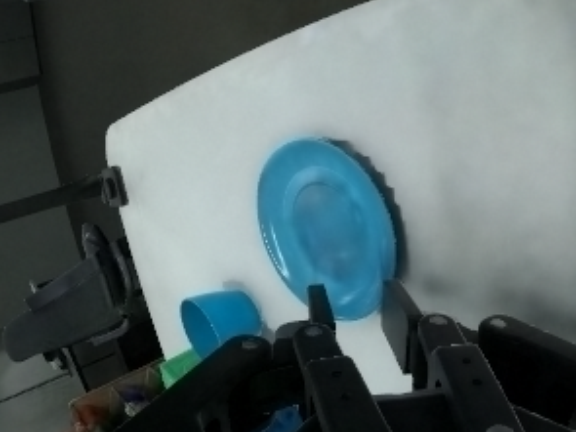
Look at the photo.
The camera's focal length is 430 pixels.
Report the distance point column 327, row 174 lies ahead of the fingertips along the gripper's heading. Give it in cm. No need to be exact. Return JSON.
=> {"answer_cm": 5}
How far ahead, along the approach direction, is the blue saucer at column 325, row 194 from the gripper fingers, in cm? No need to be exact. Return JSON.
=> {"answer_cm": 6}
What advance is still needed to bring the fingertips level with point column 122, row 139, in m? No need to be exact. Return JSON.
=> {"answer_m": 0.28}
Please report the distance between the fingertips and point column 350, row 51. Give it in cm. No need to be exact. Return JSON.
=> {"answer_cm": 11}
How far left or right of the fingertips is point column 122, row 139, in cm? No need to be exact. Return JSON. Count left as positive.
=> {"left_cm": 19}
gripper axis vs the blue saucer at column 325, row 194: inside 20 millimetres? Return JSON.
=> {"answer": false}
